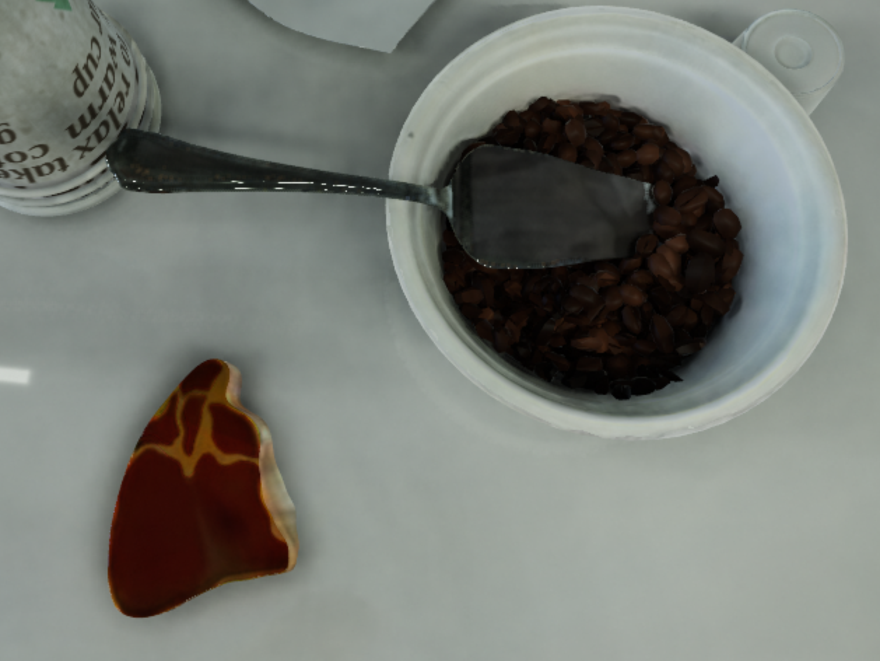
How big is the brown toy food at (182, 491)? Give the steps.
Real span ≈ 6.6 cm
Endpoints: (156, 411), (214, 587)
Span in pixels = √((214 - 156)² + (587 - 411)²) = 185 px
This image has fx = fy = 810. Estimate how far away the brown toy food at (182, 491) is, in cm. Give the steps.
Distance from the camera = focal length · real span / span in pixels = 810 · 6.6 / 185 = 28.9 cm
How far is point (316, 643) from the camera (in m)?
0.291
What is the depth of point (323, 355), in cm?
32.1
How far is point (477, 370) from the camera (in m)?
0.260
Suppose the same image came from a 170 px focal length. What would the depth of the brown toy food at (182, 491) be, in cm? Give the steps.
Distance from the camera = focal length · real span / span in pixels = 170 · 6.6 / 185 = 6.1 cm
